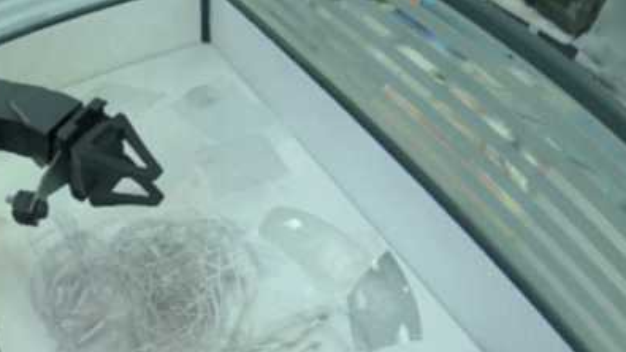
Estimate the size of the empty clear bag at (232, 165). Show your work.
Physical span ≈ 11.4 cm
Opposite edges: (204, 174), (277, 151)
Span in pixels = √((277 - 204)² + (174 - 151)²) = 77 px
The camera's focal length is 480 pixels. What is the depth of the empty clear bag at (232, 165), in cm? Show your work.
Depth = focal length × physical span / span in pixels = 480 × 11.4 / 77 = 71.1 cm
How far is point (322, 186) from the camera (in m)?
0.685
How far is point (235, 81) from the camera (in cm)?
80.8
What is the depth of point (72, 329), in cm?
49.6
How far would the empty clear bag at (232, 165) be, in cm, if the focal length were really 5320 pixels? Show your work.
Depth = focal length × physical span / span in pixels = 5320 × 11.4 / 77 = 787.6 cm
